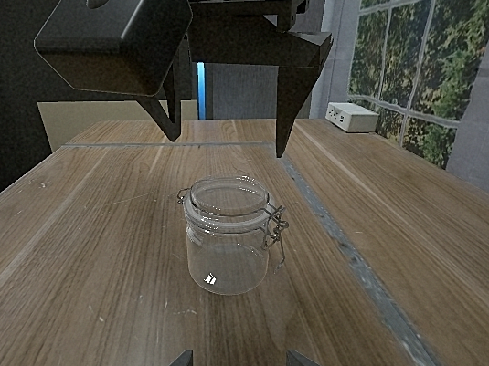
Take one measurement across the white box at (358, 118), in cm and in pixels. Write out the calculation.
True span ≈ 14.9 cm
Edge pixels: (325, 117), (379, 119)
Span in the image = √((379 − 325)² + (119 − 117)²) = 54 px
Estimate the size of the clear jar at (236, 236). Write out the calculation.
True span ≈ 10.9 cm
Edge pixels: (226, 173), (246, 291)
Span in the image = √((246 − 226)² + (291 − 173)²) = 120 px
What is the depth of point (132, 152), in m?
0.57
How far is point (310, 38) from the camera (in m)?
0.13
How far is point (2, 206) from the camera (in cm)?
38.9
